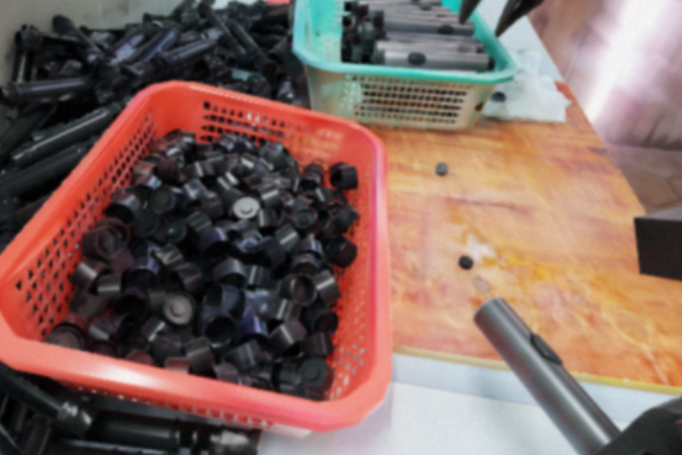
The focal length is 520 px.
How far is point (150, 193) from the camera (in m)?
0.467
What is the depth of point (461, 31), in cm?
77.4
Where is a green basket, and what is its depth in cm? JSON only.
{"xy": [324, 78], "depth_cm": 67.0}
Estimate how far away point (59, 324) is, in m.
0.359
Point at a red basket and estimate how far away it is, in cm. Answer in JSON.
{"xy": [178, 101], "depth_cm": 54.5}
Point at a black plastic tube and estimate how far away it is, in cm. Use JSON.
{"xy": [60, 89], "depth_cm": 53.5}
